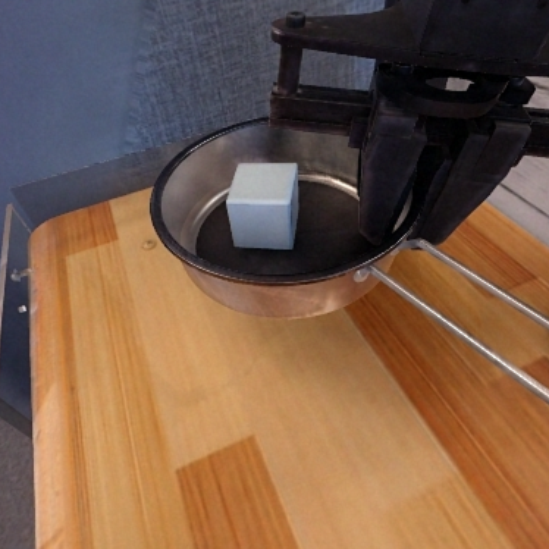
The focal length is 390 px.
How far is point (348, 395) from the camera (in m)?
0.15
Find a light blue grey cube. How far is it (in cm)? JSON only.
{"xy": [264, 198], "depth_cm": 13.7}
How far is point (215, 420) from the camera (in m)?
0.15
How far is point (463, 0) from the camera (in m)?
0.09
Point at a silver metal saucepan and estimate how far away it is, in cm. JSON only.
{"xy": [193, 207], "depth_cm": 17.0}
